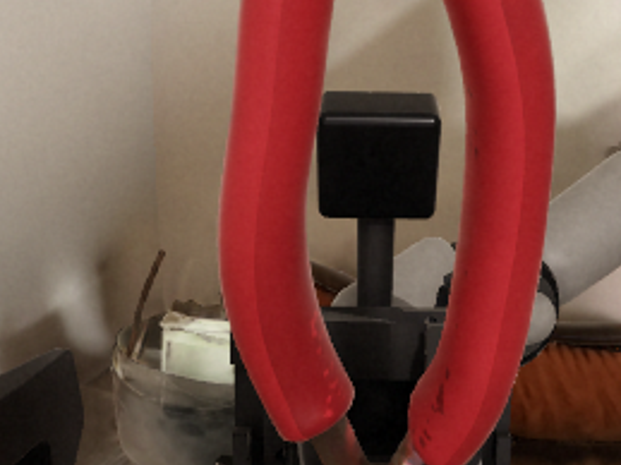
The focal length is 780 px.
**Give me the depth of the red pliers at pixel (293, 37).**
Approx. 119 millimeters

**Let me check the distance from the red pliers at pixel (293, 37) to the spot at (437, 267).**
Approx. 247 millimeters

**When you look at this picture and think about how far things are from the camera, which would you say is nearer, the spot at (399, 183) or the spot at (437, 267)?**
The spot at (399, 183)

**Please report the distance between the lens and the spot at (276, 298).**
Approx. 144 millimeters

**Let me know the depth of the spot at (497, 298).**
Approx. 137 millimeters

